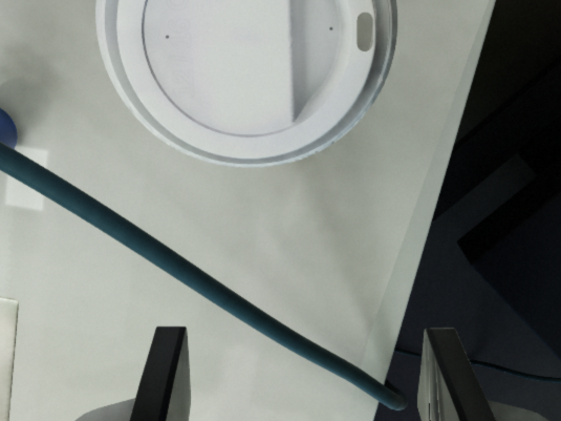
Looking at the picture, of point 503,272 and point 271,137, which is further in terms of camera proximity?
point 503,272

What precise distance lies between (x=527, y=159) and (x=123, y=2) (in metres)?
1.104

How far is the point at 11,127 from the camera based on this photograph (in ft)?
1.139

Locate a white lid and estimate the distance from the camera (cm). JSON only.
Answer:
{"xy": [281, 6], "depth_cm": 21.4}

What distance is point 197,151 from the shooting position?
239 millimetres

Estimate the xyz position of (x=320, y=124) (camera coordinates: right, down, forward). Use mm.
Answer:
(12, -26, 226)

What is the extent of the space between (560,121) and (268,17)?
1086 millimetres

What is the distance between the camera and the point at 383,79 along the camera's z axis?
0.785ft

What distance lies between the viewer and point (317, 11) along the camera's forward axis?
0.221 meters

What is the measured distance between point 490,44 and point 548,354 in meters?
0.619

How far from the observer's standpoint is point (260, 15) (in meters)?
0.215

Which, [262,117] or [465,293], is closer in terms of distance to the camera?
[262,117]

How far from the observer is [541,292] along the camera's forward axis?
3.938 feet

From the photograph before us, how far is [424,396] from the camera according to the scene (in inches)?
6.60

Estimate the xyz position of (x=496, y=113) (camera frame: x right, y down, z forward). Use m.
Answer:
(0.346, -0.155, 1.200)

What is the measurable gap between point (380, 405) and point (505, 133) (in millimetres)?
608

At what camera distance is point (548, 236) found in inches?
45.92

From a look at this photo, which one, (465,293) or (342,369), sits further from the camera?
(465,293)
